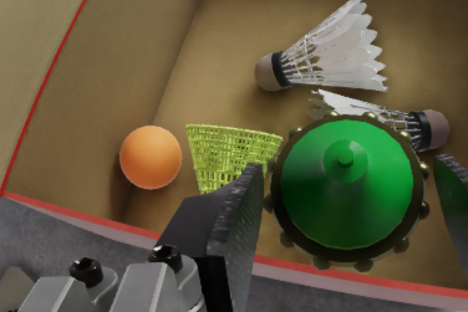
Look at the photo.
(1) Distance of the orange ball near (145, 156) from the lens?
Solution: 271 mm.
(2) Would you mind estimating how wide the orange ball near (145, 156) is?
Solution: 39 mm.
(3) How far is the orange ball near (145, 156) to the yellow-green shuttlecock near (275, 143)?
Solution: 78 mm.
